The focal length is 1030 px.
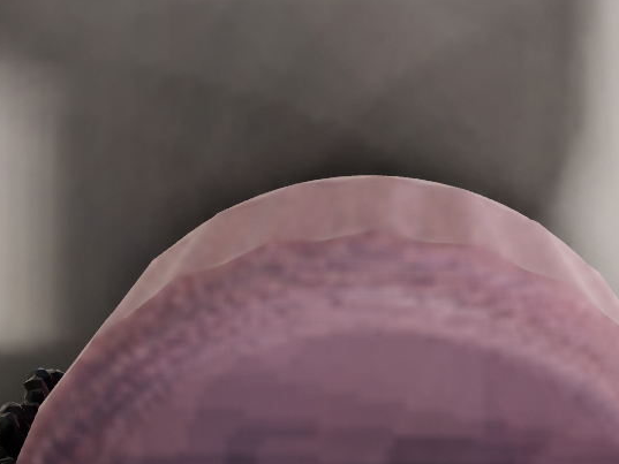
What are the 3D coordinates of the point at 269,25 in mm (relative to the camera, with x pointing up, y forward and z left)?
(20, 101, 4)

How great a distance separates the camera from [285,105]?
0.103m

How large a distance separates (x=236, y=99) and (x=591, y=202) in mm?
37

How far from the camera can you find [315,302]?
66 mm

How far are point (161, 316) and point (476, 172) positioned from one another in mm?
46

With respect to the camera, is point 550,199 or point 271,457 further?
point 550,199

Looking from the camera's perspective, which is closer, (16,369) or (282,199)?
(282,199)

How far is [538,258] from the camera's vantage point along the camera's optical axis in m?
0.073

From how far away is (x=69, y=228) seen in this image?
0.350ft

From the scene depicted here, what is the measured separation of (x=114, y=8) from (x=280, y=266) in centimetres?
4.5

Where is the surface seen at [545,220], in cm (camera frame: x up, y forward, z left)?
(0.1, 10.5, -2.4)

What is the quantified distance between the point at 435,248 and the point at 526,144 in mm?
40

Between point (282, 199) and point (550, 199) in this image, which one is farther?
point (550, 199)

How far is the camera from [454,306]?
2.58 inches

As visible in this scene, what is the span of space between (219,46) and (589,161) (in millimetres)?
39

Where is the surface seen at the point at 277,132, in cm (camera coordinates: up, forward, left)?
(1.0, 10.4, 0.3)

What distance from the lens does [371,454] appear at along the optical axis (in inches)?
2.69

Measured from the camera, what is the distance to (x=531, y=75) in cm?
10.1

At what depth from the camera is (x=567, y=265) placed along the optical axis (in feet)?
0.248

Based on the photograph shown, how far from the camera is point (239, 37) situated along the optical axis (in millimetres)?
101
